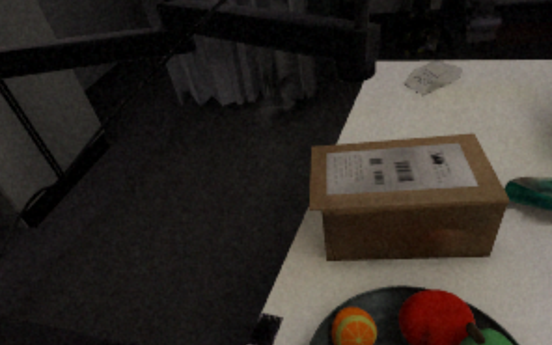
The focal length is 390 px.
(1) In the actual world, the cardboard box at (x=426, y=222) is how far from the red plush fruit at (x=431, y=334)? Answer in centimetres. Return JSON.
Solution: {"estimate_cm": 16.2}
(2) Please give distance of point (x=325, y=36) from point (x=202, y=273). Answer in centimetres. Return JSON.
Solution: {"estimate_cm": 143.0}
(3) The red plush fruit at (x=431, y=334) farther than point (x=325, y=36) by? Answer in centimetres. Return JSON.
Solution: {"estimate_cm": 9.3}
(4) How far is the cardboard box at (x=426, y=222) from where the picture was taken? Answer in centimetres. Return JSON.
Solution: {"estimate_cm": 52.9}
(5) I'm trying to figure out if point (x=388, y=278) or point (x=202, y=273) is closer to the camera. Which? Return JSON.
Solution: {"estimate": "point (x=388, y=278)"}
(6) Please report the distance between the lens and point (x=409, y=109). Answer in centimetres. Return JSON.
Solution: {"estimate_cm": 91.1}
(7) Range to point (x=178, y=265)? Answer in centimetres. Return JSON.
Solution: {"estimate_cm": 165.0}
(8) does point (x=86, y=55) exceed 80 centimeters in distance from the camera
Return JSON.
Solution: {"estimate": false}
